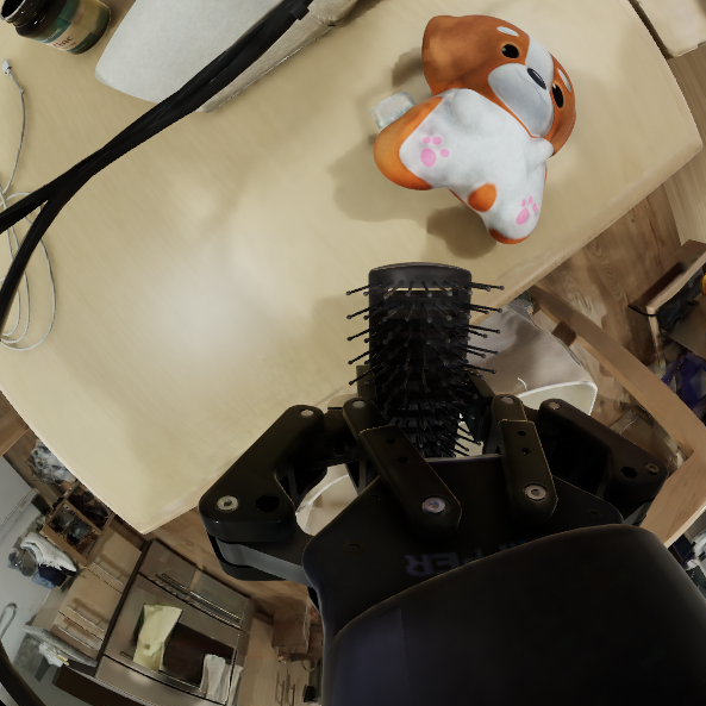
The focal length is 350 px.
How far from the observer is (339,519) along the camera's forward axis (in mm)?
76

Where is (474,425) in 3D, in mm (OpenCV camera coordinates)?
(52, 31, 141)

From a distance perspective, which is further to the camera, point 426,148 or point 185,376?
point 185,376

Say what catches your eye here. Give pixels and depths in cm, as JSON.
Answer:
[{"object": "black hair brush", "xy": [439, 325], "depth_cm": 14.2}]

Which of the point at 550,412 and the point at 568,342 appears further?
the point at 568,342

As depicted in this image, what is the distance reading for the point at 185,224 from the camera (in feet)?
0.675

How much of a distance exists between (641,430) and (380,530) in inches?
62.32

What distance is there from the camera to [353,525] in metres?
0.074

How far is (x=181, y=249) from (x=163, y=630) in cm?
188.5

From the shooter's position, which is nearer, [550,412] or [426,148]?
[550,412]

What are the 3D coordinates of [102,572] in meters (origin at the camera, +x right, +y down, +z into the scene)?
(-1.266, 1.113, 1.207)

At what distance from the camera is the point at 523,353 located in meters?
0.284

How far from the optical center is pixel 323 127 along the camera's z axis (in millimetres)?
182

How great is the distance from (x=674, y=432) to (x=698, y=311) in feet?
3.245

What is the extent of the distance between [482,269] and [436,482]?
177 millimetres

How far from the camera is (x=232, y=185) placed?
0.644 feet

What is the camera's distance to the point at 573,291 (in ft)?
3.242

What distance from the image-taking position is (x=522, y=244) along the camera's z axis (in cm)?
21.0
